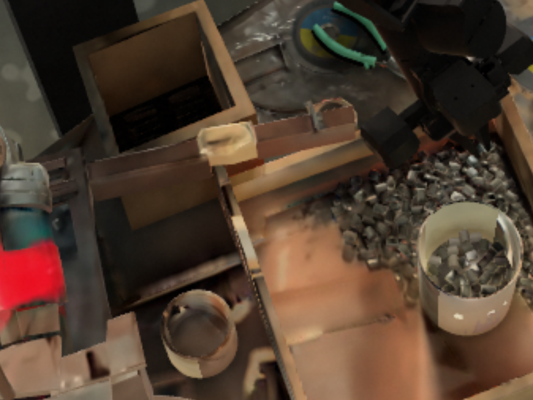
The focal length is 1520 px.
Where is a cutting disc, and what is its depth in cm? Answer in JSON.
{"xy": [312, 10], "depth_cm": 167.7}
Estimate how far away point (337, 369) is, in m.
1.460
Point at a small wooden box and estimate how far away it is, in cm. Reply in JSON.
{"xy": [108, 70], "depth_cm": 154.6}
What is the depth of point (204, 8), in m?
1.536
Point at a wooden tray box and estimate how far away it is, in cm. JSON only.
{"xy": [301, 264], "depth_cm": 151.6}
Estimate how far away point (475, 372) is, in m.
1.454
